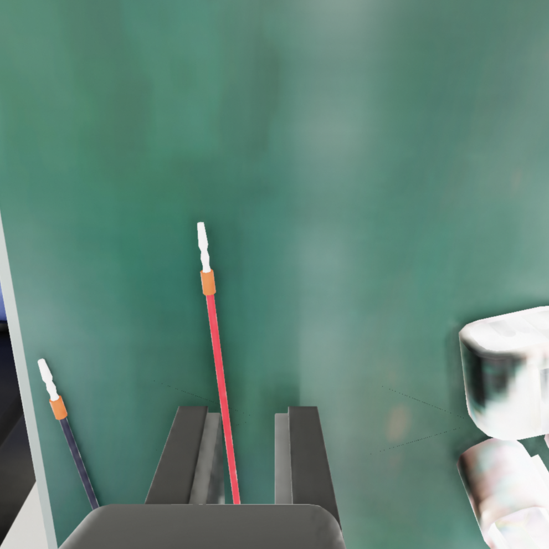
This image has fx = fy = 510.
I'd like the distance from the camera to point (311, 519).
43 mm.
Which of point (321, 455) and the black wire at pixel (62, 415) is at the greater distance from the camera?
The black wire at pixel (62, 415).
Which is the far one, point (314, 487) or the red wire at pixel (208, 272)?
The red wire at pixel (208, 272).
From this vantage point, how far off is point (293, 494)?
90 mm.
If you stretched a string from the black wire at pixel (62, 415) straight to the red wire at pixel (208, 272), how long would it be?
58 mm.
Depth-wise, how much farther is point (0, 504) than point (534, 529)?
575 mm.
Report the depth value at point (493, 337).
122 mm.
